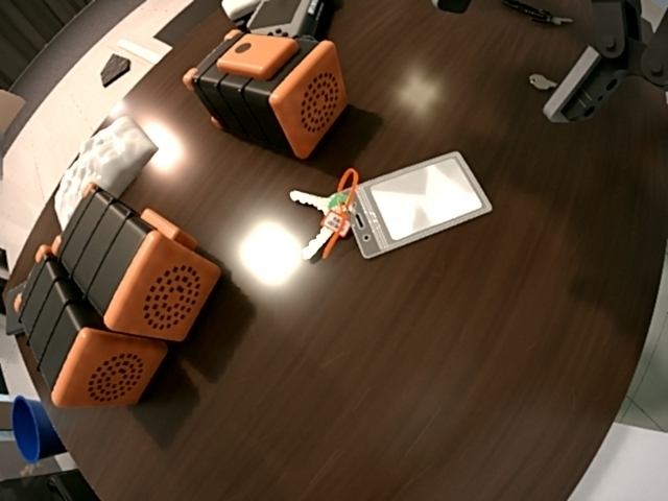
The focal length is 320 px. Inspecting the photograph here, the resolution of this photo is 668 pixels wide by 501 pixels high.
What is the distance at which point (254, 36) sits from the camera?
230 millimetres

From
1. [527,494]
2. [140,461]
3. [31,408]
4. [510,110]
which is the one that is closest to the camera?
[527,494]

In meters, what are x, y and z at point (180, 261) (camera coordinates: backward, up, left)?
(-0.204, -0.008, 0.107)

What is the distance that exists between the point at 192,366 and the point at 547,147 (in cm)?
37.6

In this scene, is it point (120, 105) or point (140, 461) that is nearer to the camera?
point (140, 461)

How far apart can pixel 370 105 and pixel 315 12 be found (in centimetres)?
17.6

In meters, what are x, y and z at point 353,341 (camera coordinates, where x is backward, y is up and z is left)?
(-0.224, -0.066, -0.014)

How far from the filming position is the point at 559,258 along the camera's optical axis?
212 mm

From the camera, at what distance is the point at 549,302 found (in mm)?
204

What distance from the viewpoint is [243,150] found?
0.301 meters

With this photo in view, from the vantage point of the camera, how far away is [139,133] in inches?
12.96

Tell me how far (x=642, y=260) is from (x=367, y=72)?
33.7 centimetres

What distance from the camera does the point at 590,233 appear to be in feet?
0.695

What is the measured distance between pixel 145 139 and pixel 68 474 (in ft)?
4.464

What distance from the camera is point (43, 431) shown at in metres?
0.730

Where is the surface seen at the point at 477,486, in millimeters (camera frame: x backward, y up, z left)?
(-170, -172, -104)

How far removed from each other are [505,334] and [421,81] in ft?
0.838

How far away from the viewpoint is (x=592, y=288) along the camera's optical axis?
7.80 inches

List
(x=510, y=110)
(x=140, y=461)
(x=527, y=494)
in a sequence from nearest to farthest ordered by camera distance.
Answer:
(x=527, y=494), (x=140, y=461), (x=510, y=110)

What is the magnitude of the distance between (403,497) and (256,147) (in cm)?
33.1

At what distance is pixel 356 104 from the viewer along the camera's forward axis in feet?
0.966

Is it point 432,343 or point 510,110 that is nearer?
point 432,343

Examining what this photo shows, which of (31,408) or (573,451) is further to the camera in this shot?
(31,408)
